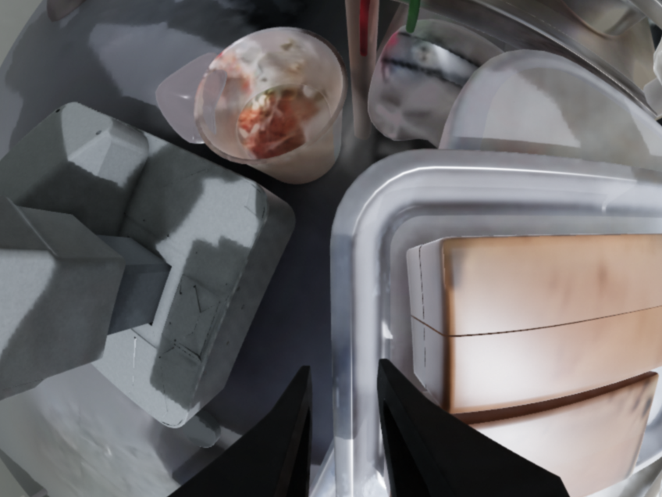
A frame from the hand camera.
offset from gripper axis to the spot at pixel x=599, y=173 (cm; positive means right and down):
(11.5, -7.5)
wrist-cam vertical offset from the tool axis to the spot at pixel x=571, y=131 (cm; positive means down):
-9.3
the spot at pixel x=571, y=131 L-R distance from jaws (cm; count right as positive):
12.8
fingertips to the spot at pixel x=599, y=173 along approach axis (cm):
2.0
